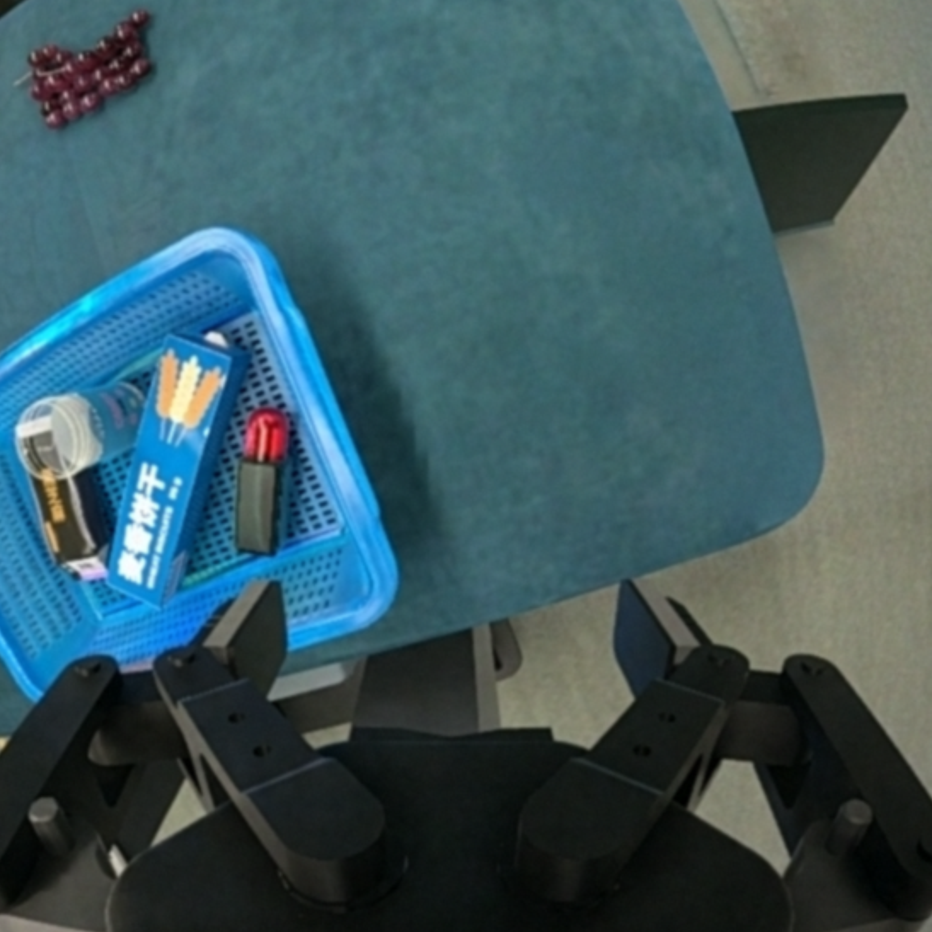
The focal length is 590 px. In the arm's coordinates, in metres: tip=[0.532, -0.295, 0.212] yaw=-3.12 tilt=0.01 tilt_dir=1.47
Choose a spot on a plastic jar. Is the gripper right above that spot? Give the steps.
Plastic jar: at (96, 431)
Going straight down, the gripper lands at: (449, 423)
Offset right in the picture ~ -0.233 m
Offset up in the picture ~ 0.017 m
Picture right, in the arm's axes = (cos(yaw), sin(yaw)) = (cos(-3.12), sin(-3.12)) = (-1.000, -0.022)
Picture up, in the arm's axes = (-sin(yaw), cos(yaw)) = (0.022, -1.000)
Move = offset right * picture right + offset up * picture up = -0.233 * (-1.000, -0.022) + 0.017 * (0.022, -1.000) = (0.233, -0.012) m
Target = tip + move = (0.532, -0.295) + (0.233, -0.012) = (0.765, -0.307) m
Length of the move = sqrt(0.233**2 + (-0.012)**2) = 0.233 m
Lined up (within 0.02 m)? 0.233 >= 0.02, so no
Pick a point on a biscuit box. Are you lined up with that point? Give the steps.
Biscuit box: at (171, 462)
Going straight down, the gripper lands at: (449, 423)
Offset right in the picture ~ -0.196 m
Offset up in the picture ~ -0.015 m
Picture right, in the arm's axes = (cos(yaw), sin(yaw)) = (cos(-3.12), sin(-3.12)) = (-1.000, -0.022)
Picture up, in the arm's axes = (-sin(yaw), cos(yaw)) = (0.022, -1.000)
Move = offset right * picture right + offset up * picture up = -0.196 * (-1.000, -0.022) + (-0.015) * (0.022, -1.000) = (0.196, 0.019) m
Target = tip + move = (0.532, -0.295) + (0.196, 0.019) = (0.728, -0.276) m
Length of the move = sqrt(0.196**2 + 0.019**2) = 0.197 m
Lined up (within 0.02 m)? 0.197 >= 0.02, so no
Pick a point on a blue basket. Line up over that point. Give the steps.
Blue basket: at (273, 316)
Going straight down, the gripper lands at: (449, 423)
Offset right in the picture ~ -0.096 m
Offset up in the picture ~ 0.080 m
Picture right, in the arm's axes = (cos(yaw), sin(yaw)) = (cos(-3.12), sin(-3.12)) = (-1.000, -0.022)
Picture up, in the arm's axes = (-sin(yaw), cos(yaw)) = (0.022, -1.000)
Move = offset right * picture right + offset up * picture up = -0.096 * (-1.000, -0.022) + 0.080 * (0.022, -1.000) = (0.098, -0.078) m
Target = tip + move = (0.532, -0.295) + (0.098, -0.078) = (0.630, -0.373) m
Length of the move = sqrt(0.098**2 + (-0.078)**2) = 0.125 m
Lined up before the move (within 0.02 m)? 0.125 >= 0.02, so no
